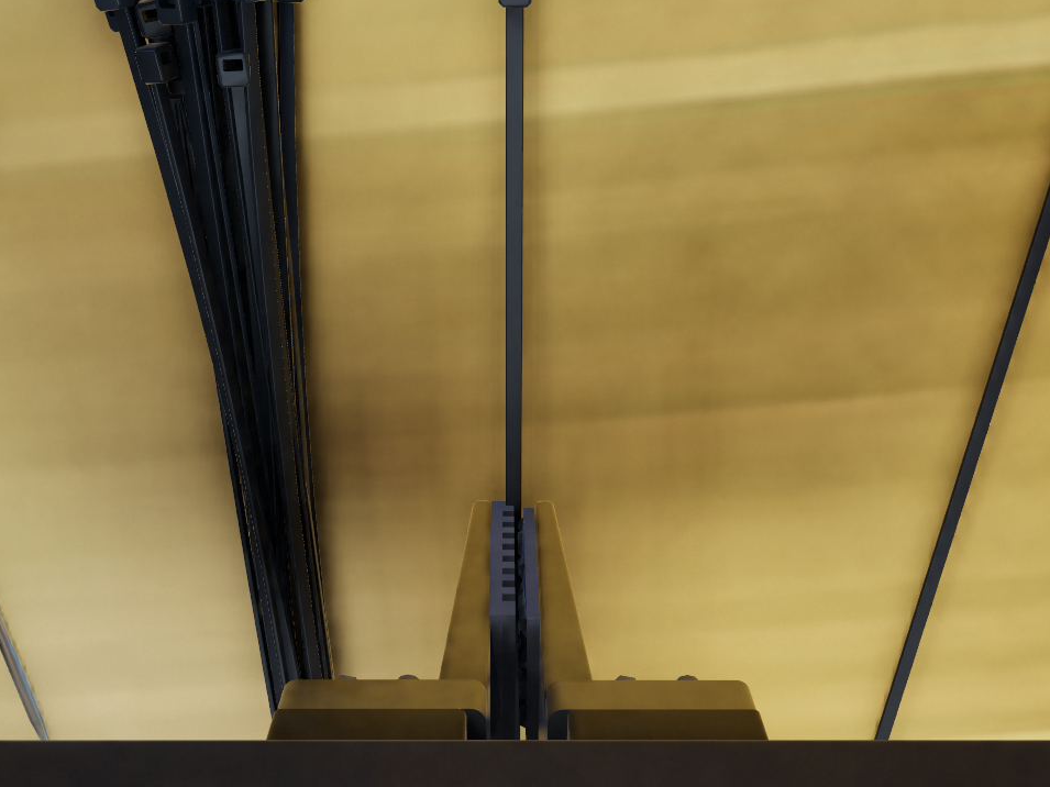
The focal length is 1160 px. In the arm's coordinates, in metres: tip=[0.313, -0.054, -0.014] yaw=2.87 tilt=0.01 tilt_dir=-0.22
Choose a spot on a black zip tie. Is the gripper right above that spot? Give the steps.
Black zip tie: pixel (1028, 273)
Where the gripper would land: (513, 508)
Offset right in the picture ≈ 0.094 m
Offset up in the picture ≈ 0.050 m
Picture right, in the arm's axes = (cos(yaw), sin(yaw)) = (cos(2.87), sin(2.87)) = (-0.963, 0.268)
Picture up, in the arm's axes = (-sin(yaw), cos(yaw)) = (-0.268, -0.963)
Move = offset right × picture right + offset up × picture up = 0.094 × (-0.963, 0.268) + 0.050 × (-0.268, -0.963) = (-0.104, -0.023) m
Goal = tip + move = (0.313, -0.054) + (-0.104, -0.023) = (0.209, -0.077) m
Length of the move = √((-0.104)² + (-0.023)²) = 0.107 m
Lined up (within 0.02 m)? 0.107 ≥ 0.02, so no
